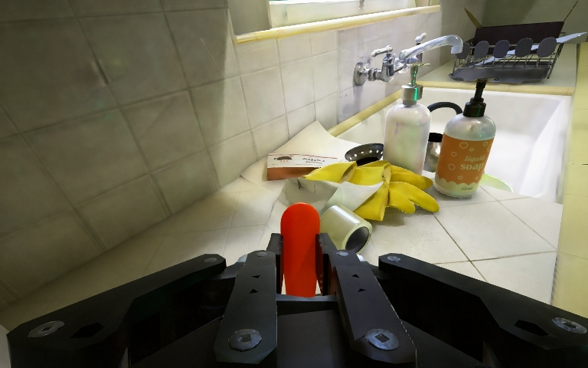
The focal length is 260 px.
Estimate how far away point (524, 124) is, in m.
0.931
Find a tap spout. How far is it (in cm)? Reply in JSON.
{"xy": [435, 43], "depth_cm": 71.1}
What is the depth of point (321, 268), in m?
0.118
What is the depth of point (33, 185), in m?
0.326
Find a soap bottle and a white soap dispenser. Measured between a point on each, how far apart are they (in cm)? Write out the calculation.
Soap bottle: pixel (457, 165), depth ≈ 40.4 cm
White soap dispenser: pixel (400, 132), depth ≈ 43.4 cm
Difference in the image plane ≈ 9.6 cm
Depth difference = 43.4 - 40.4 = 3.0 cm
Total distance = sqrt(difference in the image plane^2 + depth difference^2) = sqrt(9.6^2 + 3.0^2) = 10.1 cm
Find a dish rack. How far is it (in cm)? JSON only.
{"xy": [540, 70], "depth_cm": 105.5}
